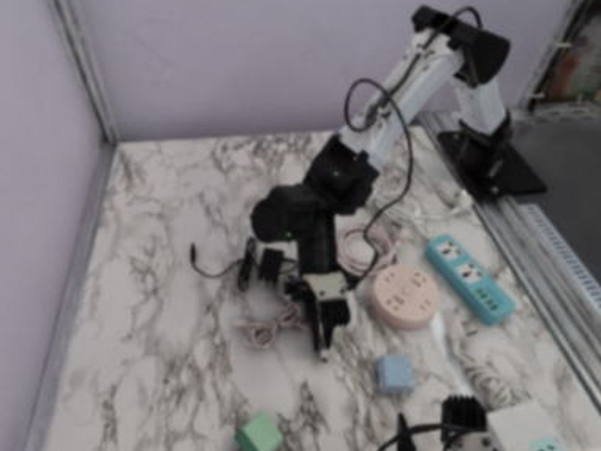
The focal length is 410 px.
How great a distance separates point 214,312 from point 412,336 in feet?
0.981

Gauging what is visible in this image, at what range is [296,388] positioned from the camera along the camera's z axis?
1.871 feet

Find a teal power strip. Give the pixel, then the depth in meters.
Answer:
(475, 277), 0.664 meters

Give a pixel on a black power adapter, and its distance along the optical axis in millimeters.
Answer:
(264, 272), 656 millimeters

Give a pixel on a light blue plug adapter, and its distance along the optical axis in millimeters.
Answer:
(393, 380), 556 millimeters

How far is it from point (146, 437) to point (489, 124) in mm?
712

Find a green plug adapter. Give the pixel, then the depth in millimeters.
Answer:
[269,439], 504 millimeters

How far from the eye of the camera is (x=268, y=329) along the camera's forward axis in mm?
598

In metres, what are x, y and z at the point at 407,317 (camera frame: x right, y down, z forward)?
(0.156, 0.132, 0.614)

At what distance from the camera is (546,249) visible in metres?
0.752

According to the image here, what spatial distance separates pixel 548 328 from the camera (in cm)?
65.9

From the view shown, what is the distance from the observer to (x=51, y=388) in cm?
57.1

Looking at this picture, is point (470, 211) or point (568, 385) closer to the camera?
point (568, 385)

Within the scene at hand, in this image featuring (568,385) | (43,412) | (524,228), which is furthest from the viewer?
(524,228)

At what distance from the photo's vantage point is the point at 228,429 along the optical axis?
1.751ft

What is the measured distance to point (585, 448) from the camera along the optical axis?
1.771ft

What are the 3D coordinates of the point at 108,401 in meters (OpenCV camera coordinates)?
(-0.248, 0.225, 0.549)

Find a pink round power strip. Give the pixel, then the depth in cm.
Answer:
(399, 288), 64.6 cm

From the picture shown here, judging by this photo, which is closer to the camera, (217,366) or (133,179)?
(217,366)

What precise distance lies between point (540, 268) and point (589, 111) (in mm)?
622

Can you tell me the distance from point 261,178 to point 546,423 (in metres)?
0.600

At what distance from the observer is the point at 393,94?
0.505 metres
